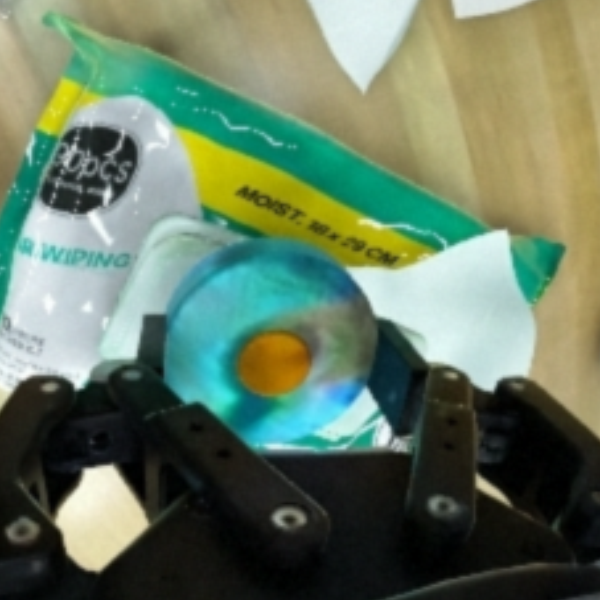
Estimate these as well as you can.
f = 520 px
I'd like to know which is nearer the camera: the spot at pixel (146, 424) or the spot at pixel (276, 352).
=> Of the spot at pixel (146, 424) and the spot at pixel (276, 352), nearest the camera position is the spot at pixel (146, 424).
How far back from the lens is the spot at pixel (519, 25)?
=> The spot at pixel (519, 25) sits 203 mm from the camera.
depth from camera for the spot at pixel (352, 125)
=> The picture puts the spot at pixel (352, 125) at a depth of 212 mm.
